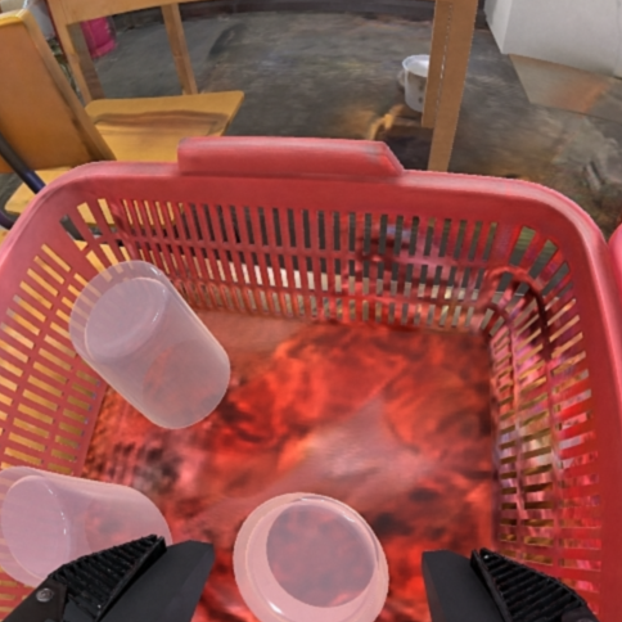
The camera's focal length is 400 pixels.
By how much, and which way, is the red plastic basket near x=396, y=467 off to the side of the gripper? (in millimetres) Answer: 37 millimetres right
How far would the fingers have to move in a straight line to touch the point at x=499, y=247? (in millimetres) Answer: approx. 160 millimetres
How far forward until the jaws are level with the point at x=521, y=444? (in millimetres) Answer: approx. 45 millimetres
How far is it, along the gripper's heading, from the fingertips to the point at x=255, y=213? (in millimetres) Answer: approx. 62 millimetres
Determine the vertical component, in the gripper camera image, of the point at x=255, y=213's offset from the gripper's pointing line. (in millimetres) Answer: 134 millimetres up
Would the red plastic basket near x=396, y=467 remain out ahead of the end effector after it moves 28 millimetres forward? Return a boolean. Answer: true
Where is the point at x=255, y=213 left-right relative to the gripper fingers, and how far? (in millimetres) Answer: 36 millimetres left
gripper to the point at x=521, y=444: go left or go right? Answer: right
